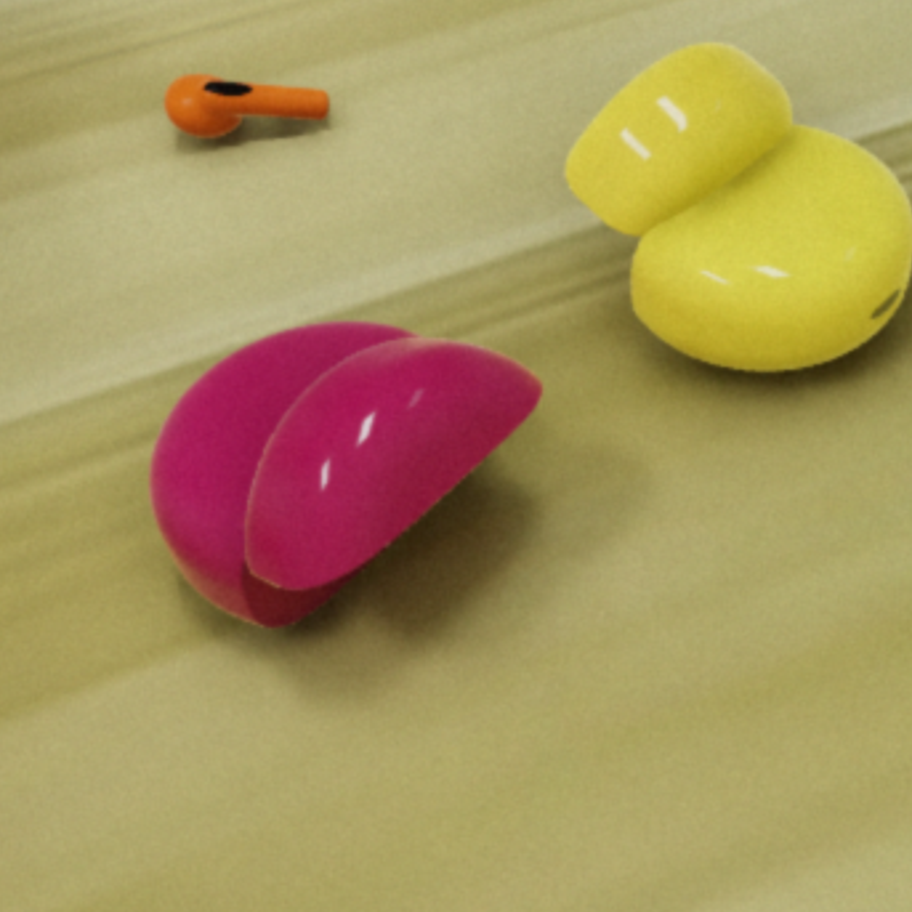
(1) depth of the magenta charging case at 336,402
Solution: 0.155 metres
(2) I need the actual distance from the magenta charging case at 336,402 to the yellow charging case at 737,248, not the on-screen one.
Solution: 0.071 metres
(3) Which is nearer in depth, the yellow charging case at 737,248 or the orange earbud at 198,118?
Solution: the yellow charging case
